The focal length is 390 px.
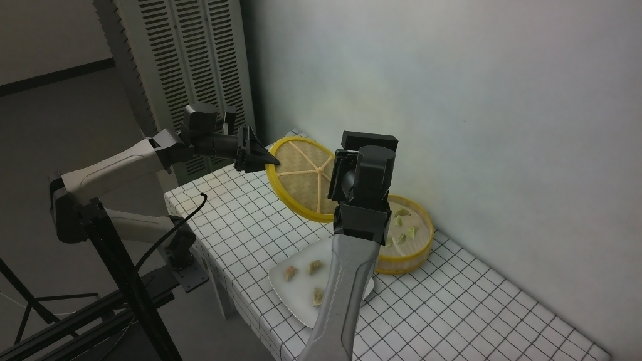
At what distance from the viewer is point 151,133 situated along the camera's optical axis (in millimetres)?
1590

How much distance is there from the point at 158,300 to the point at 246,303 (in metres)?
0.227

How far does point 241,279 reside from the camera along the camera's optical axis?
107.2 centimetres

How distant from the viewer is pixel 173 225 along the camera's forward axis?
97.9 cm

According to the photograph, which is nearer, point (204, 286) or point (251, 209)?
point (251, 209)

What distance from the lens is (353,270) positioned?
49.3 centimetres

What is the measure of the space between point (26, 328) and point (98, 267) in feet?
1.242

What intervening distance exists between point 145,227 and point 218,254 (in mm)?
271

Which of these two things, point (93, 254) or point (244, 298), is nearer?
point (244, 298)

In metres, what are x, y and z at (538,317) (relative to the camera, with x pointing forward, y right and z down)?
(0.992, 0.560, 0.352)

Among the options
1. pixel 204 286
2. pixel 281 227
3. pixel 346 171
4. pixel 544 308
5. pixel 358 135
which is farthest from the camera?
pixel 204 286

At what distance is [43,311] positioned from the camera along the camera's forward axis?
4.674 feet

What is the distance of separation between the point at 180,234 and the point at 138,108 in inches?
33.84

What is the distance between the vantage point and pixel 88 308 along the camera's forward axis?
0.994 m

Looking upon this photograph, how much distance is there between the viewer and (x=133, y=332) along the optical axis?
0.971 metres

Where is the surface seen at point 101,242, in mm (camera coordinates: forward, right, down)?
(487, -277, 78)

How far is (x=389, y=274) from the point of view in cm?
108.5
